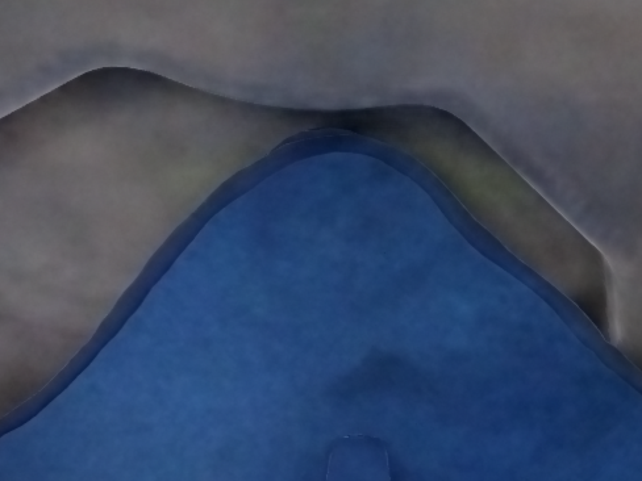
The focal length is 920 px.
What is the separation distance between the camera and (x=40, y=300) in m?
0.173

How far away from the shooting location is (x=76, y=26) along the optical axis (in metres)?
0.106

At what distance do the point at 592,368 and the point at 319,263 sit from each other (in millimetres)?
43

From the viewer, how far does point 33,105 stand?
0.139m

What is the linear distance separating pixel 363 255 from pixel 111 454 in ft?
0.166

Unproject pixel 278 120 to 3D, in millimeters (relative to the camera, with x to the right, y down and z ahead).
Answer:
(-6, -17, 138)

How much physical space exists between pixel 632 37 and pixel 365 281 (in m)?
0.050

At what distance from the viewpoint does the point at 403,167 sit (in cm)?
12.7

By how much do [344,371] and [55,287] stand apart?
2.58 inches

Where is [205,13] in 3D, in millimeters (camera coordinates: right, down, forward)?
(-12, -24, 103)

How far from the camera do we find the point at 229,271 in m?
0.133

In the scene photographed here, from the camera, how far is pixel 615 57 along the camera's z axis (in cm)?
10.4

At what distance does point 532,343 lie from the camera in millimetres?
130

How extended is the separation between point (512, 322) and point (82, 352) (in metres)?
0.066

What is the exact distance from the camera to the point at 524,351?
0.426 ft

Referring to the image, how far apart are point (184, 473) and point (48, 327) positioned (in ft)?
0.158

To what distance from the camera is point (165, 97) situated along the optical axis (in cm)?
13.6

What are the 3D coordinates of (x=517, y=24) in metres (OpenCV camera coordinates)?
(0.022, -0.024, 0.102)
